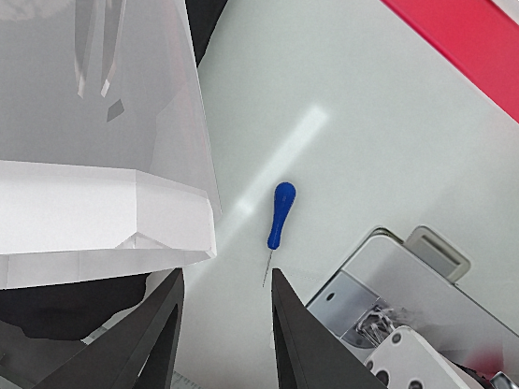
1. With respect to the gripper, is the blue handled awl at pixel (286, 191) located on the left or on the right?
My answer: right.
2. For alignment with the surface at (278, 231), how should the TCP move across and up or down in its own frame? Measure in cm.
The sideways and vertical offset from the gripper's axis to the surface at (278, 231) is 4.0cm to the right and 9.7cm down.
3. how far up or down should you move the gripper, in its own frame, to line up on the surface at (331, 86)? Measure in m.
The up/down offset of the surface at (331, 86) from the tool axis, in the gripper's frame, is 0.033m up.
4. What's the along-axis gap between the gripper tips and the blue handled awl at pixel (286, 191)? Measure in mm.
It's 163mm.
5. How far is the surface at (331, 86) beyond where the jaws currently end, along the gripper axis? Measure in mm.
210mm ahead.
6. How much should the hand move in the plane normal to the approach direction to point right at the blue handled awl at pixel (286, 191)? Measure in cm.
It's 4.6cm to the right and 5.4cm down in the gripper's frame.
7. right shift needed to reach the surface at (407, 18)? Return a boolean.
True
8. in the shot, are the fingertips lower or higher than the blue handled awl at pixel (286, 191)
The fingertips are lower in the shot.
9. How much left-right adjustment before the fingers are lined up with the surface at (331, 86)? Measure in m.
0.089m to the right, approximately.
